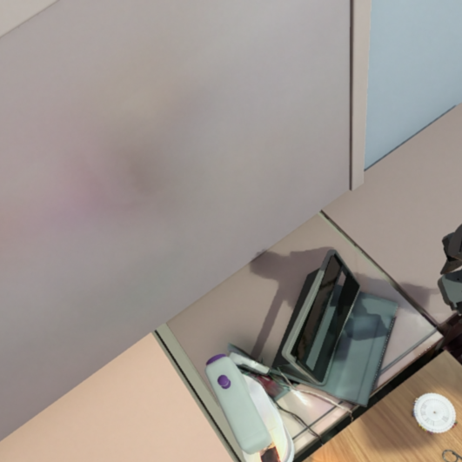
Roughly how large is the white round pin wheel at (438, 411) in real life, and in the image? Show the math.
Real size ≈ 7.8 cm
Edge pixels: (415, 418), (454, 408)
Size in the image = √((454 - 415)² + (418 - 408)²) = 40 px
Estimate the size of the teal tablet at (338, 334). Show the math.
Real size ≈ 25.0 cm
Edge pixels: (318, 388), (359, 283)
Size in the image = √((359 - 318)² + (388 - 283)²) = 113 px
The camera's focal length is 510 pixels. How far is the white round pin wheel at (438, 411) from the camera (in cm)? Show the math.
Depth = focal length × real size / size in the image = 510 × 7.8 / 40 = 99.5 cm
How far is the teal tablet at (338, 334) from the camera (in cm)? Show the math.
Depth = focal length × real size / size in the image = 510 × 25.0 / 113 = 112.8 cm
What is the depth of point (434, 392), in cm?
103.8
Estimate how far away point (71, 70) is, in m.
0.662
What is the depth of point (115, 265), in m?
1.001
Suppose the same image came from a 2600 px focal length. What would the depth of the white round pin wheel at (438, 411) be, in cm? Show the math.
Depth = focal length × real size / size in the image = 2600 × 7.8 / 40 = 507.0 cm
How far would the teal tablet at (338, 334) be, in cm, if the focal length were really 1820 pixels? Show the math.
Depth = focal length × real size / size in the image = 1820 × 25.0 / 113 = 402.7 cm
